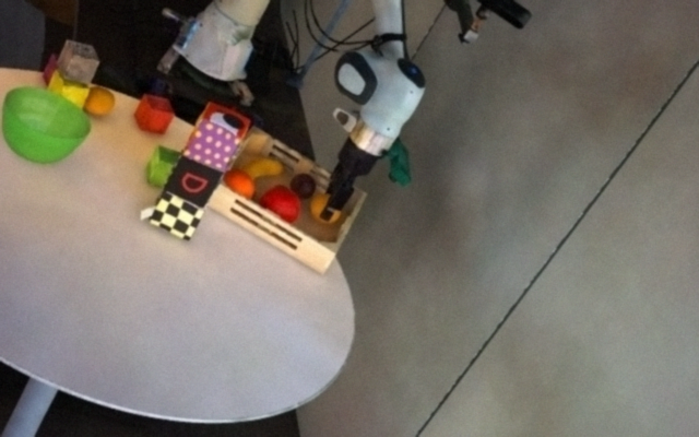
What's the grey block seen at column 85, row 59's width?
About 0.08m.

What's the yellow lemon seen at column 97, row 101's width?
About 0.05m.

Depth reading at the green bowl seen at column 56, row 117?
About 2.06m.

